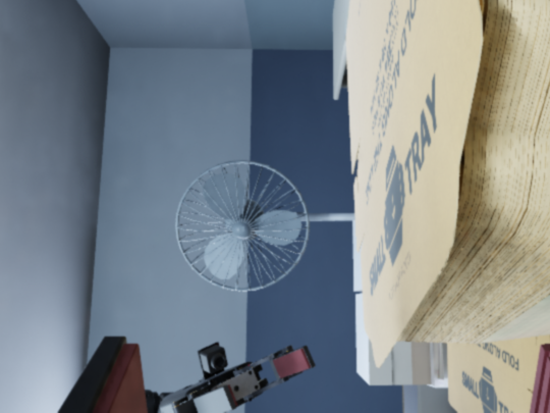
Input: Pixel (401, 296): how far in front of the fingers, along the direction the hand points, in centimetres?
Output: 3.9
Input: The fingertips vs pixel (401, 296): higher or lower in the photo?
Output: lower
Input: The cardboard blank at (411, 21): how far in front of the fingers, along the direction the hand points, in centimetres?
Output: 5.6
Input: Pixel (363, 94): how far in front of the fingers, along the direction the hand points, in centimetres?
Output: 16.9
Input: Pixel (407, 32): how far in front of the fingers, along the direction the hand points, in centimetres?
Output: 6.1
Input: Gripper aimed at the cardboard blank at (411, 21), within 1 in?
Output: no
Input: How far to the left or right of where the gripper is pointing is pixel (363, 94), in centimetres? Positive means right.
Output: +1.8
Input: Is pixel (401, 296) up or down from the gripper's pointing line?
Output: down
